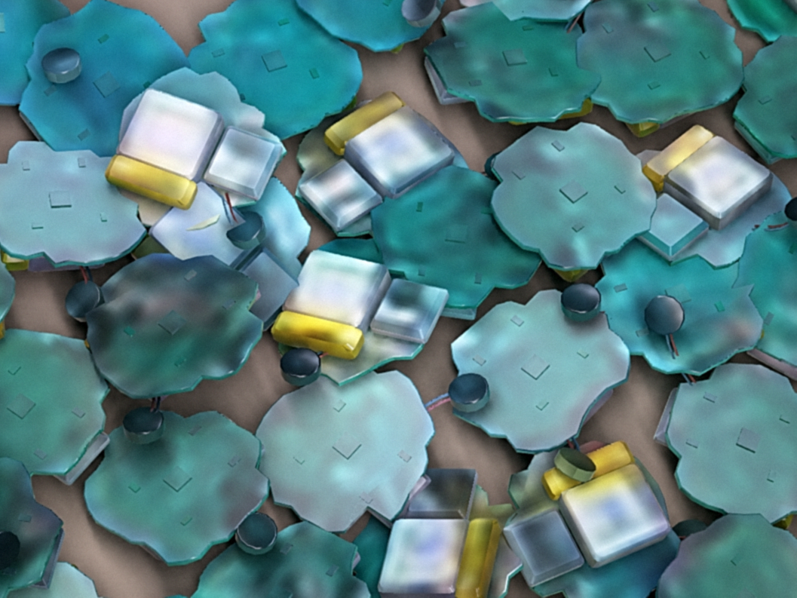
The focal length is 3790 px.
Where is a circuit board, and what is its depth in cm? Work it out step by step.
Position in the image: (528, 61)
Endpoints: (425, 65), (742, 65)
Size in pixels = 742 - 425 = 317 px
Physical size: about 4.9 cm
Depth = focal length * physical size / size in pixels = 3790 * 4.9 / 317 = 58.6 cm
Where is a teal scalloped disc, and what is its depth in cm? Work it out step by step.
Position in the image: (173, 507)
Endpoints: (84, 499), (263, 474)
Size in pixels = sqrt((263 - 84)^2 + (499 - 474)^2) = 181 px
Physical size: about 2.6 cm
Depth = focal length * physical size / size in pixels = 3790 * 2.6 / 181 = 54.4 cm
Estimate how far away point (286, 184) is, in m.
0.57
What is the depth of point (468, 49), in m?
0.58
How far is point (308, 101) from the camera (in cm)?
57.4
